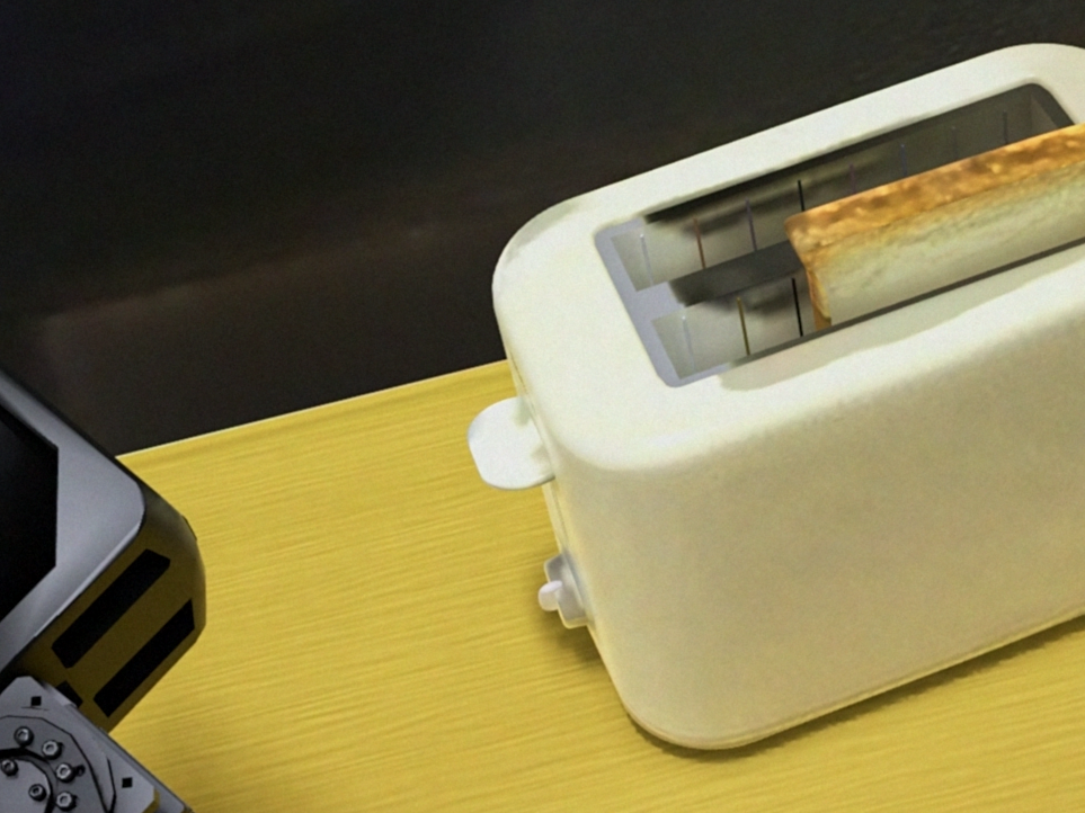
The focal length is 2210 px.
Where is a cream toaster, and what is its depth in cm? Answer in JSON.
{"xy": [870, 563], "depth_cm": 72.3}
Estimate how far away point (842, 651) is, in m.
0.750
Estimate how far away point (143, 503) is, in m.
0.507
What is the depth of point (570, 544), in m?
0.754
